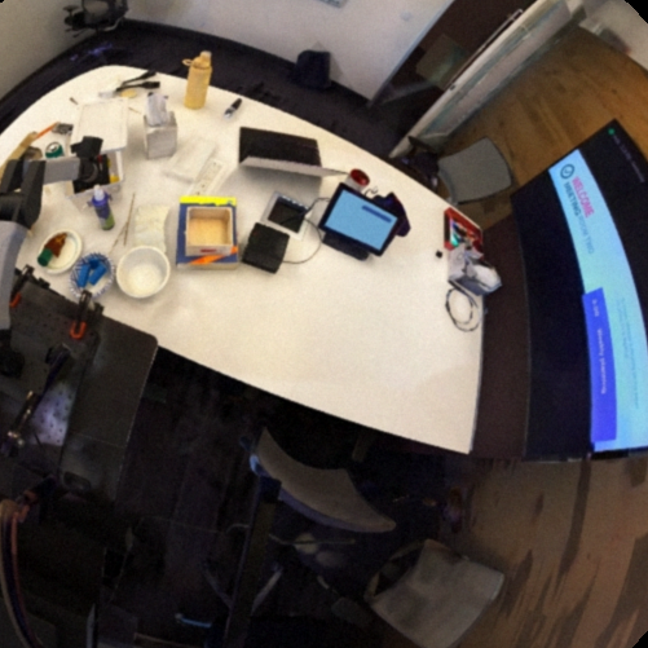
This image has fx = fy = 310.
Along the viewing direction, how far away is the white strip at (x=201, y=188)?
933 millimetres
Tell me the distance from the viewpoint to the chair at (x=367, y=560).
1146 millimetres
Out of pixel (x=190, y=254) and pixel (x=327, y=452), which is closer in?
pixel (x=190, y=254)
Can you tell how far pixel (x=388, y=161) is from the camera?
1810 millimetres
